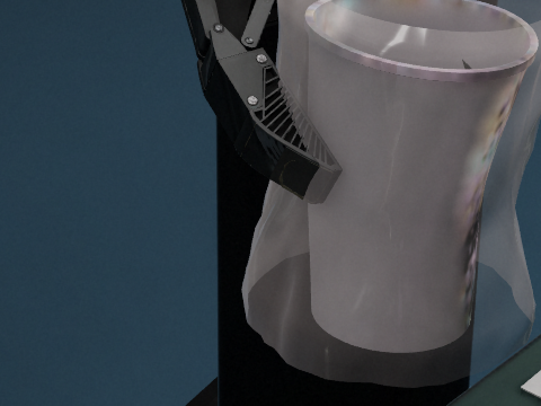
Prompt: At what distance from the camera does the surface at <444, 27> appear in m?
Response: about 0.90 meters

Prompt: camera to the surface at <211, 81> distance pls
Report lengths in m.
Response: about 0.86 meters

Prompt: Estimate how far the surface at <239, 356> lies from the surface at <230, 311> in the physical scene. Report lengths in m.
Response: about 0.04 meters

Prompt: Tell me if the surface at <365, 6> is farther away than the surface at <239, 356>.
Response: no

